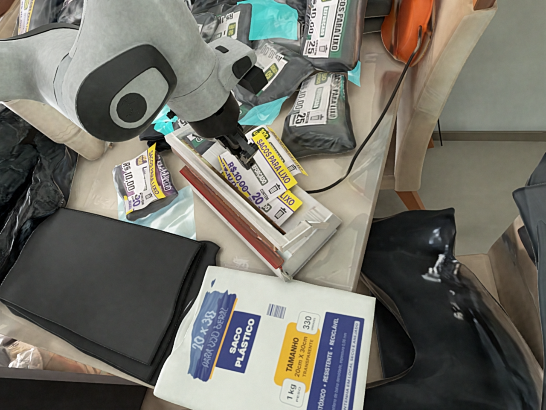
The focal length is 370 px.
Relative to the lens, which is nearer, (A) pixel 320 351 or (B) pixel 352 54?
(A) pixel 320 351

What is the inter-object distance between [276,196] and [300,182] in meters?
0.099

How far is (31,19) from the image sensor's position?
1.035 meters

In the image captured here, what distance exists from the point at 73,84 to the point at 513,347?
0.729 meters

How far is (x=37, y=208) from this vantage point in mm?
866

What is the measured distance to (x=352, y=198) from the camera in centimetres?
67.0

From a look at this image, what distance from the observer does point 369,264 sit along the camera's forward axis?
0.750m

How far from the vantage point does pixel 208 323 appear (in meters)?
0.628

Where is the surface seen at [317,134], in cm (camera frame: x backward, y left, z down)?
(-70.4, -8.4, -13.3)

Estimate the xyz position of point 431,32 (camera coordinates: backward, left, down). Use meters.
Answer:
(-0.677, -0.288, -0.313)

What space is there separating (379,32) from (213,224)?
555 mm

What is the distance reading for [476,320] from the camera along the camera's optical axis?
2.112 feet

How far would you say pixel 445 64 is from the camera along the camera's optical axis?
640 mm

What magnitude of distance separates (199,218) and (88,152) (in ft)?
1.280

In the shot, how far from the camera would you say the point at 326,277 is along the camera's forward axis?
622mm

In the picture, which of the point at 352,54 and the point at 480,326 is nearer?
the point at 480,326

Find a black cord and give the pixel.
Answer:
(370, 136)

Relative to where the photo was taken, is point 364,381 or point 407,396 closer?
point 364,381

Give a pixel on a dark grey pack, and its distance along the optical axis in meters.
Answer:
(329, 28), 0.717 meters
